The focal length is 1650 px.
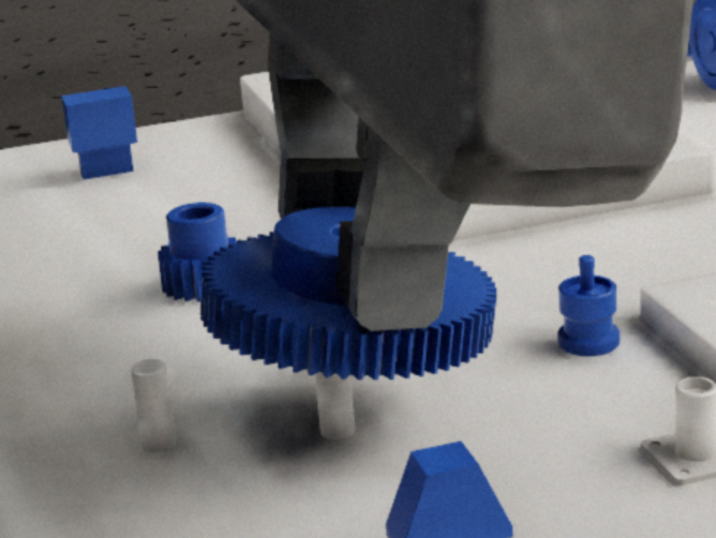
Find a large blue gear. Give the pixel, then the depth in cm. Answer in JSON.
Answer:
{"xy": [246, 310], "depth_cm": 32.7}

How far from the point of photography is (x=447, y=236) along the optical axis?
1.032 ft

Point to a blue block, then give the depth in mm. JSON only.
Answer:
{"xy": [456, 529], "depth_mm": 295}

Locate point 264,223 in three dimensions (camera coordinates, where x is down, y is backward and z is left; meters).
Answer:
(-0.013, -0.479, 0.027)

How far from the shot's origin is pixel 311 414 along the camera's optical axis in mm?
369

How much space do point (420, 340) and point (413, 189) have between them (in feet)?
0.12

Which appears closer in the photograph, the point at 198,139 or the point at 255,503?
the point at 255,503

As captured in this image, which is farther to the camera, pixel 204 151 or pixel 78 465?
pixel 204 151

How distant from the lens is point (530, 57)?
0.763 feet

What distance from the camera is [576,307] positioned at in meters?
0.38

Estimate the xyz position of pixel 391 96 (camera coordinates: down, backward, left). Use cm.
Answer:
(-2.8, -26.3, -0.5)

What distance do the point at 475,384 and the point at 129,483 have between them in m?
0.08

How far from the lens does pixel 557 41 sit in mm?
233

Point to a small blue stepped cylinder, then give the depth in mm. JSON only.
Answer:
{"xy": [586, 320], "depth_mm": 381}

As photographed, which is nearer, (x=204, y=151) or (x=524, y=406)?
(x=524, y=406)

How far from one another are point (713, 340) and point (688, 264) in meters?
0.06

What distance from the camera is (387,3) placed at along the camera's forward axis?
10.39 inches

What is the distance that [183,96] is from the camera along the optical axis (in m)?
0.63

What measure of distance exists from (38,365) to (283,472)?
0.09m

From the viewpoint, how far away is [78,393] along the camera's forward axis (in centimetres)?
38.7
